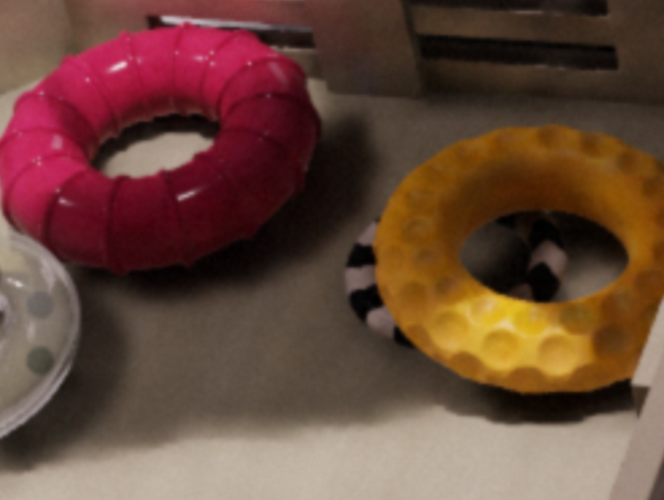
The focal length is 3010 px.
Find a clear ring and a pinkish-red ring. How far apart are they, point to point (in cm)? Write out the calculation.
Clear ring: pixel (6, 271), depth ≈ 83.6 cm
Pinkish-red ring: pixel (255, 163), depth ≈ 84.1 cm
Difference across the image ≈ 7.5 cm
Depth difference = 84.1 - 83.6 = 0.5 cm
Straight-line distance = √(difference across the image² + depth difference²) = √(7.5² + 0.5²) = 7.5 cm
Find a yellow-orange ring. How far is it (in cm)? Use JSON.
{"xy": [624, 177], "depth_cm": 79.2}
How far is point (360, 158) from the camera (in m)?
0.868
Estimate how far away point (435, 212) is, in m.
0.790
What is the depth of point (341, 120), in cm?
88.4
